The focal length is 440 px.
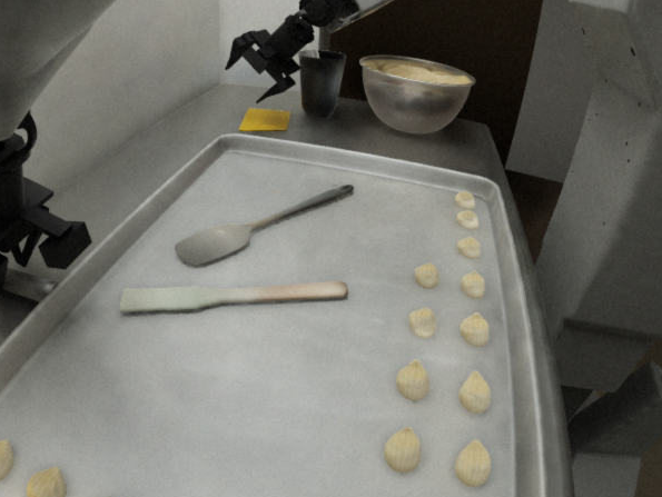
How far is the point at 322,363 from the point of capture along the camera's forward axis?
1.219ft

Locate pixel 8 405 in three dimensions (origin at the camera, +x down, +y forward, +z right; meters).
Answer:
(0.132, 0.282, -0.265)

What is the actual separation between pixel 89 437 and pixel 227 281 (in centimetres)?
21.2

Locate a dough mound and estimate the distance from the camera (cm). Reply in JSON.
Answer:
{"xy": [406, 460], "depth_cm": 28.8}

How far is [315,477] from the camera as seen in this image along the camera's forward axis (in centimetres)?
28.3

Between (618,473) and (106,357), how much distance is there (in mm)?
895

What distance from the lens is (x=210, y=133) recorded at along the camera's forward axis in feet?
2.529

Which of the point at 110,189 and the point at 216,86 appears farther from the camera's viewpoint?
the point at 216,86

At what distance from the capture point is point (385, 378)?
0.364m

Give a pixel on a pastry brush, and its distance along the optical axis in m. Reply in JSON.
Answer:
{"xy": [203, 295], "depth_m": 0.411}

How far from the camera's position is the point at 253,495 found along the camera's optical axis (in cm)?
26.6

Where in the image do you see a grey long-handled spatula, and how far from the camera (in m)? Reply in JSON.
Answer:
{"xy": [226, 236], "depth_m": 0.496}

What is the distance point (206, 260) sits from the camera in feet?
1.513

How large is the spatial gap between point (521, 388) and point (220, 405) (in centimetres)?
25.1

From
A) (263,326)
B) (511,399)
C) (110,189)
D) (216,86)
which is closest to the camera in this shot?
(511,399)

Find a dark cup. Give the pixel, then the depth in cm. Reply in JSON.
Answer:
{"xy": [315, 95], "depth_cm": 84.0}

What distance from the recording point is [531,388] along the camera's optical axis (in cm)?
33.2

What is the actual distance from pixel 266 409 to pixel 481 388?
0.576 ft

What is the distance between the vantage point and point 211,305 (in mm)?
414

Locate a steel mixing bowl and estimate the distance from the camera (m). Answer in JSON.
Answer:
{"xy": [422, 115], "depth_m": 0.785}

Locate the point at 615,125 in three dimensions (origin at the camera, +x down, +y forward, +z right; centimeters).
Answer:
(-13.6, 41.5, 32.2)

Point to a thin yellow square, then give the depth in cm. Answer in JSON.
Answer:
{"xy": [273, 122], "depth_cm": 82.9}

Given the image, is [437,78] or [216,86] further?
[216,86]
